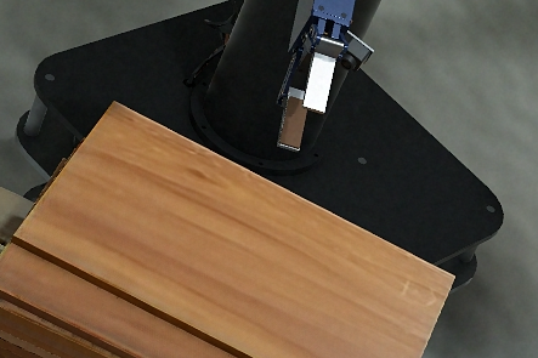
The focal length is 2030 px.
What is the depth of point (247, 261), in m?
1.845
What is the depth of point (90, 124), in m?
2.587
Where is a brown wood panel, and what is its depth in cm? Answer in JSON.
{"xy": [188, 233], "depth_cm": 184.0}
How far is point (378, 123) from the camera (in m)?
2.826
